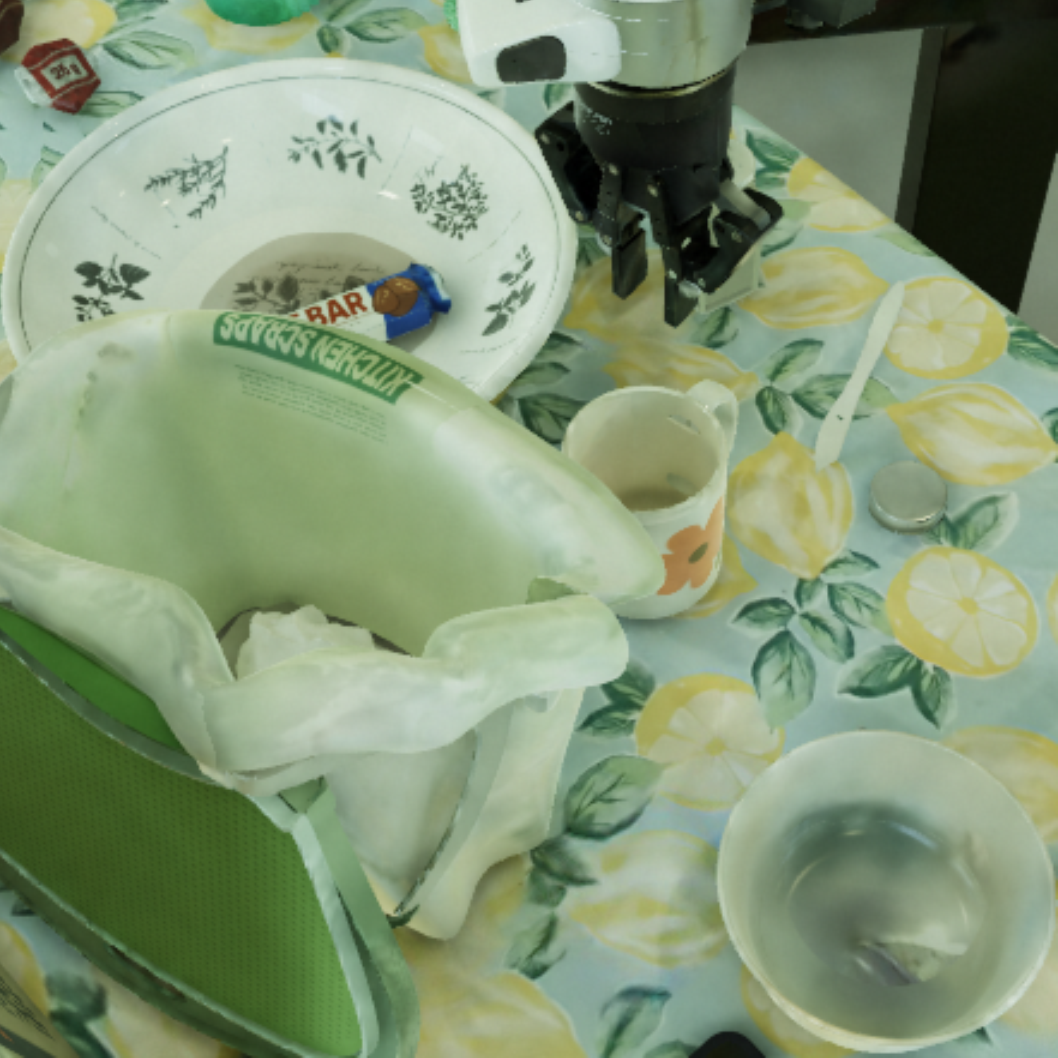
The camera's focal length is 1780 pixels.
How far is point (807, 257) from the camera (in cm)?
108.9
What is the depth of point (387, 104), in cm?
113.2
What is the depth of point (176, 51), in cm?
126.4
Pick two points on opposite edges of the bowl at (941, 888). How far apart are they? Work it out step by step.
Physical size ~ 14.3 cm
Edges: (765, 769), (1006, 1009)
Size in pixels = sqrt((1006 - 765)**2 + (1009 - 769)**2) = 340 px
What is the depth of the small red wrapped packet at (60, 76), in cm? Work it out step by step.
Physical size ~ 5.1 cm
Edges: (26, 54), (91, 97)
Size in pixels = sqrt((91 - 26)**2 + (97 - 54)**2) = 78 px
Distance = focal length * physical size / size in pixels = 1780 * 5.1 / 78 = 116.4 cm
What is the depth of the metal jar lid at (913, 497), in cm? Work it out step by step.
Physical size ~ 4.1 cm
Edges: (869, 497), (947, 497)
Size in pixels = 947 - 869 = 78 px
Distance = focal length * physical size / size in pixels = 1780 * 4.1 / 78 = 93.6 cm
